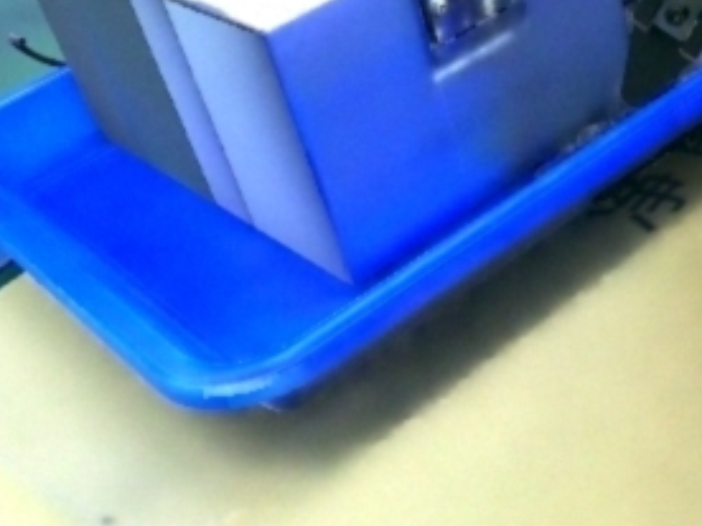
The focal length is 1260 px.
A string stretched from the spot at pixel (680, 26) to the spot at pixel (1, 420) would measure 22.4 centimeters.
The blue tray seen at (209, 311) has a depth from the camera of 39.1 centimeters.
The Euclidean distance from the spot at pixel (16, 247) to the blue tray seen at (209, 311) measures 6.1 centimeters.
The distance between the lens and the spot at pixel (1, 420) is 38.2 centimeters.
